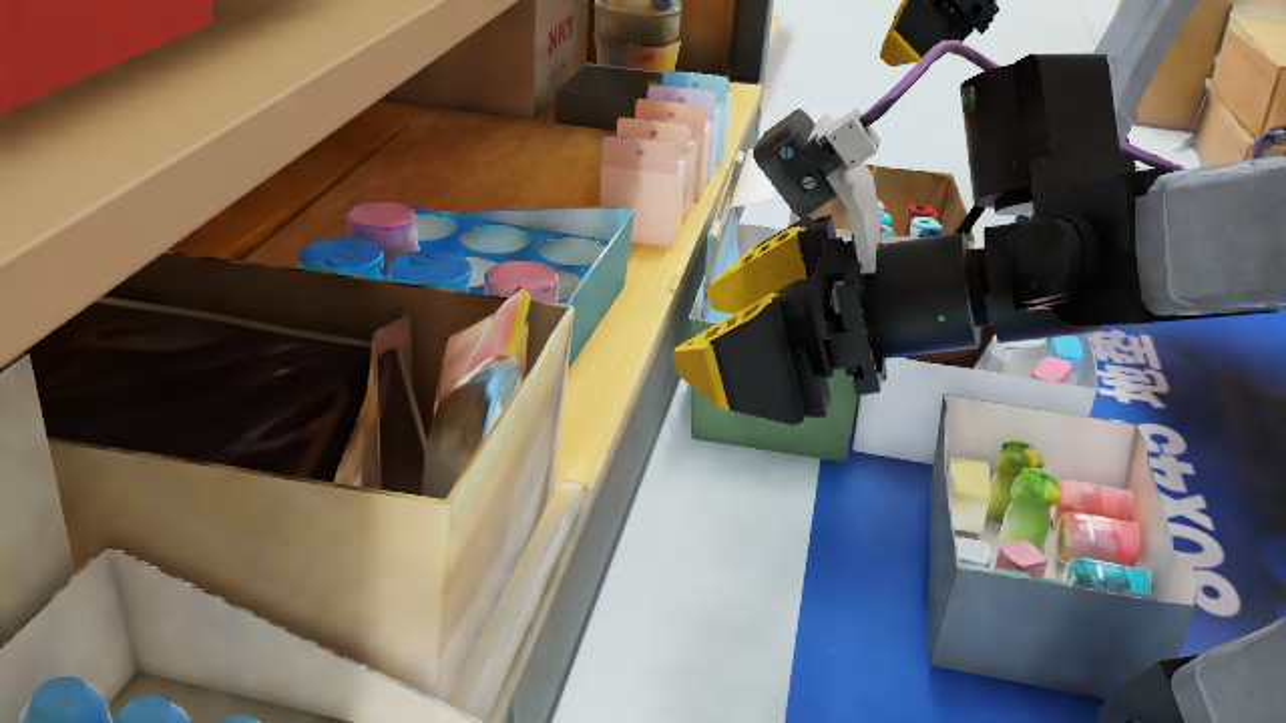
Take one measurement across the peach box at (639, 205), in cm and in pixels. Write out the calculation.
True span: about 7.7 cm
Edges: (636, 242), (645, 141)
Span in pixels = sqrt((645 - 636)^2 + (242 - 141)^2) = 101 px
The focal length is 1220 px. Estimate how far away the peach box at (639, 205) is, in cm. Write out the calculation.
Distance from the camera = focal length * true span / span in pixels = 1220 * 7.7 / 101 = 93.0 cm
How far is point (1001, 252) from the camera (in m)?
0.563
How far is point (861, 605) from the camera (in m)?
0.741
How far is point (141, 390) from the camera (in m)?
0.524
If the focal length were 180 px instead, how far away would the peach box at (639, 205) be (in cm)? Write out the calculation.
Distance from the camera = focal length * true span / span in pixels = 180 * 7.7 / 101 = 13.7 cm
